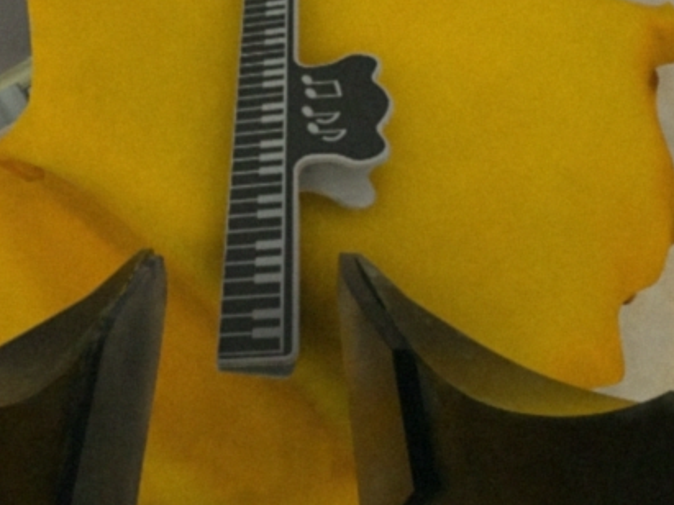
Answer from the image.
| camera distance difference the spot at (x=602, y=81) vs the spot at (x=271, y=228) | 0.07 meters |
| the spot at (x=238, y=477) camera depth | 0.19 meters |
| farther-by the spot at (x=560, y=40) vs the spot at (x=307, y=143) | 0.06 meters |
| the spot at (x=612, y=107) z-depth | 0.21 meters |
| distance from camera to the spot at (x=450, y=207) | 0.18 meters |
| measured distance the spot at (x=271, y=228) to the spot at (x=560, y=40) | 0.14 meters |
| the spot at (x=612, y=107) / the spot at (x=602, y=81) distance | 0.01 meters |
